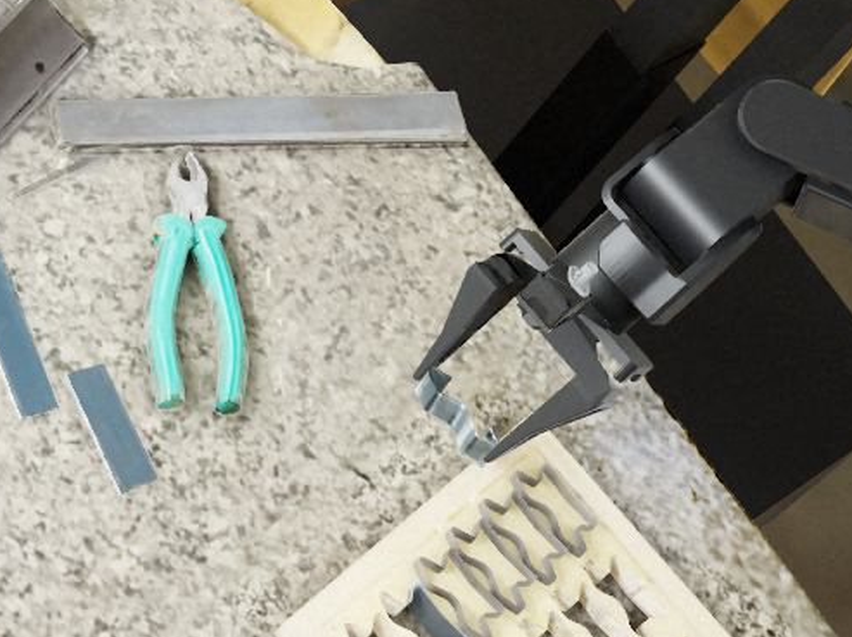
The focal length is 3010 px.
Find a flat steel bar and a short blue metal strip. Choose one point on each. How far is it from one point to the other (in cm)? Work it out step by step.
Flat steel bar: at (116, 119), depth ≈ 172.7 cm
Short blue metal strip: at (133, 473), depth ≈ 162.6 cm
Gap in the image plane ≈ 19.4 cm
Depth gap = 172.7 - 162.6 = 10.1 cm
Distance = √(gap in the image plane² + depth gap²) = √(19.4² + 10.1²) = 21.9 cm
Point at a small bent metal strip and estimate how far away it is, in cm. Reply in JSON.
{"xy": [438, 382], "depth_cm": 168.4}
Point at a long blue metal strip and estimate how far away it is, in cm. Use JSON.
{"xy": [12, 361], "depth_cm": 162.7}
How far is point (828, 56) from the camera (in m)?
2.340
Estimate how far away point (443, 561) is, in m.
1.665
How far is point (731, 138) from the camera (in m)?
1.641
